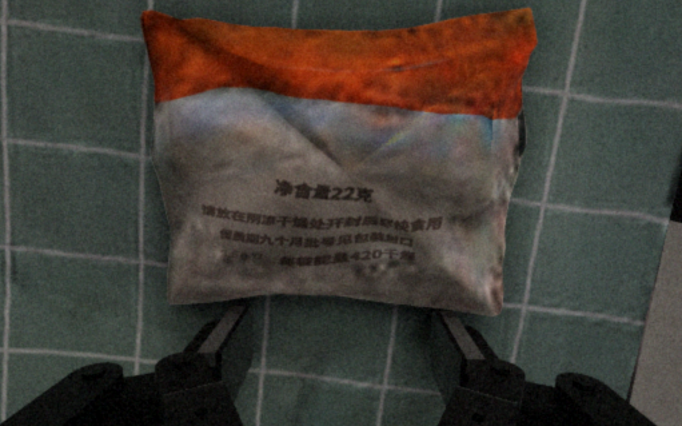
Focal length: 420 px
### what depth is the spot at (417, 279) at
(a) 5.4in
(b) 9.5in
a

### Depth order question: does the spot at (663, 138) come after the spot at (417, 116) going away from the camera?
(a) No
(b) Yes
b

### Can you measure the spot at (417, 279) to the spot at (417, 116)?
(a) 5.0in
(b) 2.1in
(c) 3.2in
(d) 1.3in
b

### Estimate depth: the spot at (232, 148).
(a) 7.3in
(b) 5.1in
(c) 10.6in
b

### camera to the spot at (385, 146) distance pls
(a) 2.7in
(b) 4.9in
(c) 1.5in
b

